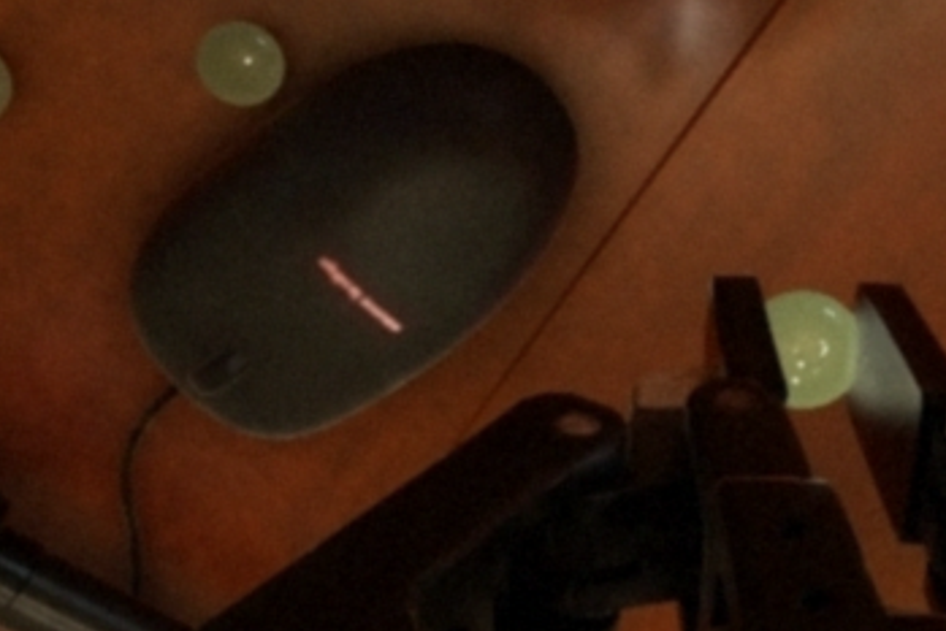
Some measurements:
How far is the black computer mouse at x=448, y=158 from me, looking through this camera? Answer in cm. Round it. 22 cm
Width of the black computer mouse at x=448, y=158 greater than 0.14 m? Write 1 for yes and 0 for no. 0
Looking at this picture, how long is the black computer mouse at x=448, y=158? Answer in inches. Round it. 4 in
